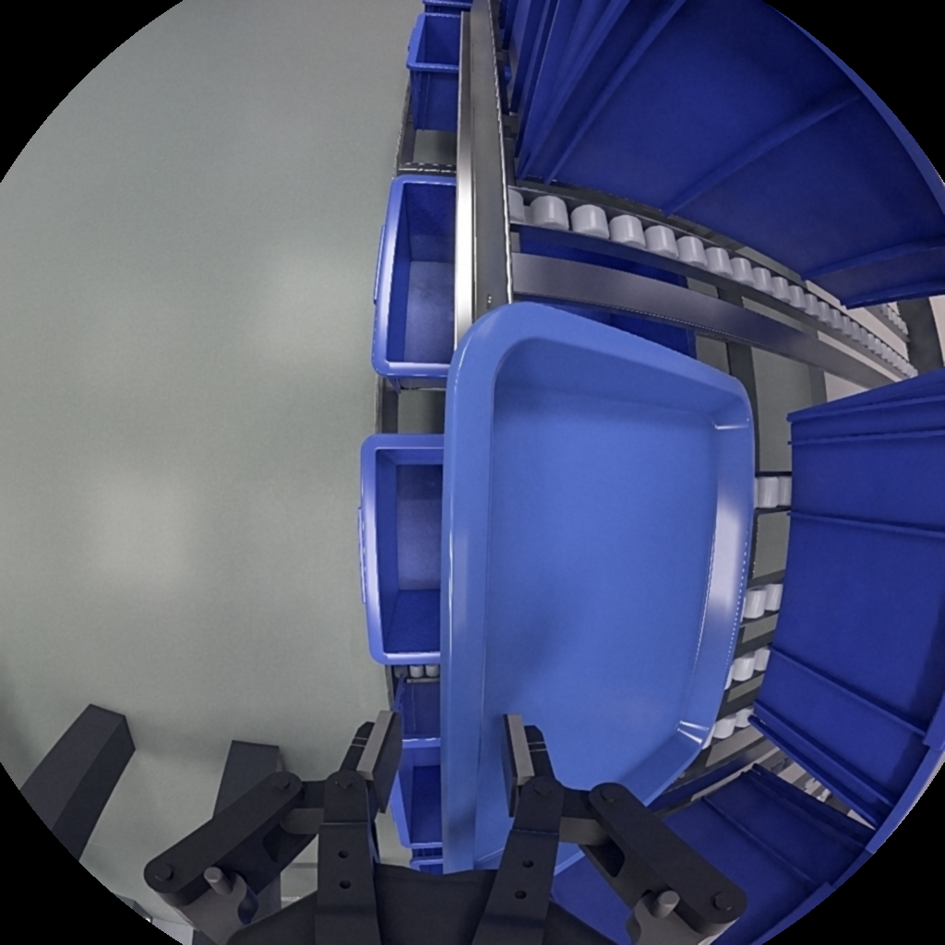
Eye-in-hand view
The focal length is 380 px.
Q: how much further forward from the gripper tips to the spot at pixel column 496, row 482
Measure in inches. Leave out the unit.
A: 0.8
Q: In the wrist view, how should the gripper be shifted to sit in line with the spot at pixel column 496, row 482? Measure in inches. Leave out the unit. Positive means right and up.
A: (+0.7, +3.8)
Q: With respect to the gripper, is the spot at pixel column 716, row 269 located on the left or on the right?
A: right
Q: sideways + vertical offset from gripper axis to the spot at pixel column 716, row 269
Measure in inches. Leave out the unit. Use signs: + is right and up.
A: (+8.8, +10.9)
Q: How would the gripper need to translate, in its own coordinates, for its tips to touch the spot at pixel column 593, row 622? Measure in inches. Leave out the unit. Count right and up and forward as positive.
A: (+2.7, +1.0, +2.0)
